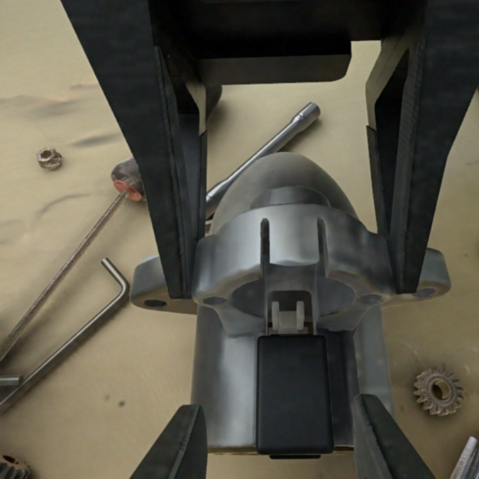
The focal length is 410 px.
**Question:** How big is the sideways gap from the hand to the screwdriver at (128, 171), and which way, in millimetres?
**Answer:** Left by 87 mm

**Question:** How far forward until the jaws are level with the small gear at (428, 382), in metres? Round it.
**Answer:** About 0.08 m

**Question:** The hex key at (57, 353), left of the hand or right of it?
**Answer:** Left

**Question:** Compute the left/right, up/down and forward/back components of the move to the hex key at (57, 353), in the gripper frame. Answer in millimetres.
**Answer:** Left by 112 mm / down by 77 mm / forward by 98 mm

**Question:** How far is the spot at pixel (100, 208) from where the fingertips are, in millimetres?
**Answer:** About 211 mm

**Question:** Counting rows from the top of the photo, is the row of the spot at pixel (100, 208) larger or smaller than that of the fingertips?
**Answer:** Smaller

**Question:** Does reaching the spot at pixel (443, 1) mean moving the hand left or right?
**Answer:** Right

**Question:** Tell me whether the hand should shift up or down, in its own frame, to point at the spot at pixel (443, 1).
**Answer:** Up

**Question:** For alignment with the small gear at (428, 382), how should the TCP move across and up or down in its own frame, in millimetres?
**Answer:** Right by 75 mm / down by 78 mm

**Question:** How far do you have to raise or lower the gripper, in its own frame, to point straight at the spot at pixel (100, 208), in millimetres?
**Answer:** Down by 30 mm

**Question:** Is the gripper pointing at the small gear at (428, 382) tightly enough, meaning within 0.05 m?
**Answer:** No

